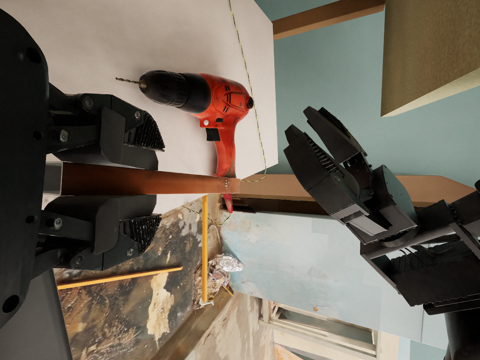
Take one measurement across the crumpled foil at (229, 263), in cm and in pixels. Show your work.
Actual size ≈ 14.8 cm
Opposite edges: (220, 259), (241, 270)
Size in pixels = √((241 - 220)² + (270 - 259)²) = 24 px
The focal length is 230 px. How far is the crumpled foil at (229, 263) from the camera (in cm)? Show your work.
Distance = focal length × actual size / size in pixels = 230 × 14.8 / 24 = 141.8 cm
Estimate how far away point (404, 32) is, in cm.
47.5
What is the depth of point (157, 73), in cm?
26.9
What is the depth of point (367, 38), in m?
1.179
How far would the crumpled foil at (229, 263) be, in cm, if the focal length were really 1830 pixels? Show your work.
Distance = focal length × actual size / size in pixels = 1830 × 14.8 / 24 = 1128.5 cm
